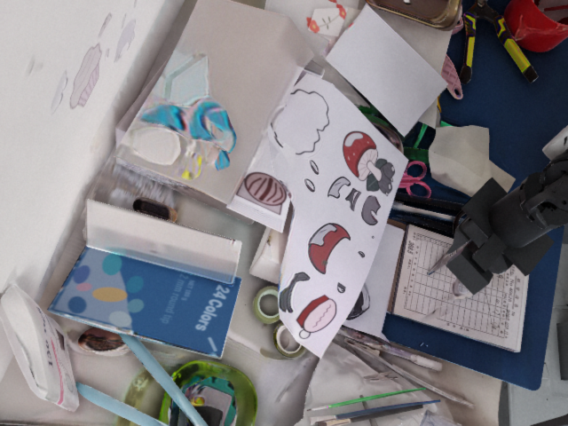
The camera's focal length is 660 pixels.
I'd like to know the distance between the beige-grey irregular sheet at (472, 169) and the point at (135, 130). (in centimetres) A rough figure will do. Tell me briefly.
~47 cm
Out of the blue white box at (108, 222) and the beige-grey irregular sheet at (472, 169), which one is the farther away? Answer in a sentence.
The beige-grey irregular sheet is more distant.
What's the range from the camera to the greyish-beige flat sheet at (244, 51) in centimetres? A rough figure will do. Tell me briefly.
78 cm.
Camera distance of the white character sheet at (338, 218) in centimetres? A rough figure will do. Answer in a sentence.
It's 77 cm away.
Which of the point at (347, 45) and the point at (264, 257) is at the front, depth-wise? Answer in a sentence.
The point at (264, 257) is closest.
